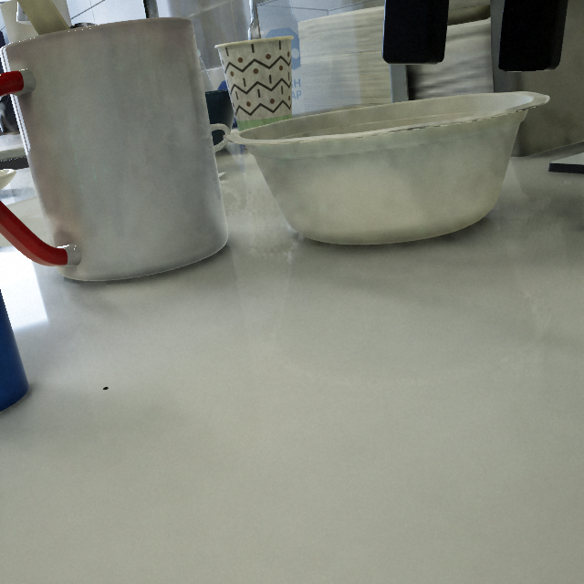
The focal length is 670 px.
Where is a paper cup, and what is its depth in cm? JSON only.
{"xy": [248, 67], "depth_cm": 71.1}
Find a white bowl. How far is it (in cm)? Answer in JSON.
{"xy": [461, 178], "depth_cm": 28.2}
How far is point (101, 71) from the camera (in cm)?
27.8
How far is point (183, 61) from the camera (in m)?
0.300
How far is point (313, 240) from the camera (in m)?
0.333
